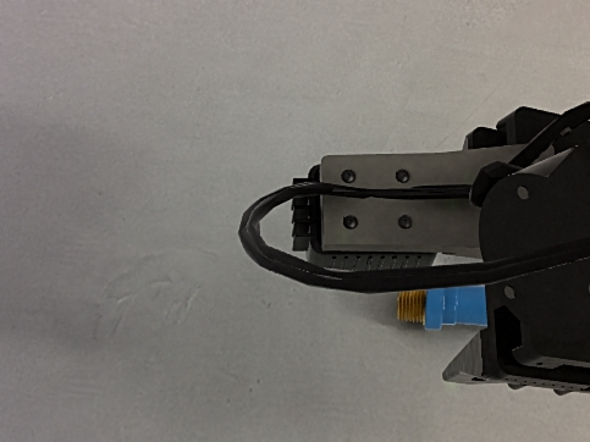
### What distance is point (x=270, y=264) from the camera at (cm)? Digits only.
50.2

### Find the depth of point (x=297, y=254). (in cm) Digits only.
87.2

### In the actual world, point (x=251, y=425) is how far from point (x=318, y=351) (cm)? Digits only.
5.1

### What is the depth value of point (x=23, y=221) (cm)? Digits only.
88.7

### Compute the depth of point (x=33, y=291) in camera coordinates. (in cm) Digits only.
87.7

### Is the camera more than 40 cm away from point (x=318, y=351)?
Yep

